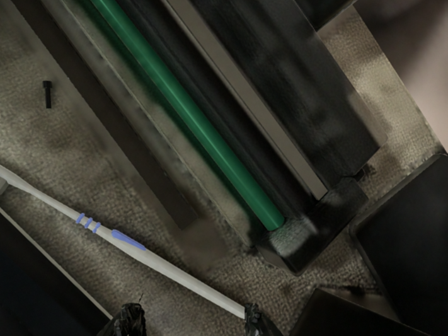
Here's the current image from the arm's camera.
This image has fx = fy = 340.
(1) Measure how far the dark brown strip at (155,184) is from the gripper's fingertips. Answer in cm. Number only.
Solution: 11.6
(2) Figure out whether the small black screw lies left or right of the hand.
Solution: left
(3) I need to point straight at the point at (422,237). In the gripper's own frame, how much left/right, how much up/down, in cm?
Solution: right: 16.6; down: 6.8
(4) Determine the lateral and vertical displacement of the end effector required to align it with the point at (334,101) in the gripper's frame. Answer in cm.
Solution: right: 7.7; up: 3.9
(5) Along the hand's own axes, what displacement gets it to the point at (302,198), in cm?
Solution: right: 6.0; down: 1.5; forward: 10.4
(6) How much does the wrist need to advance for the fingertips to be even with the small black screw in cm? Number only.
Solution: 11.5
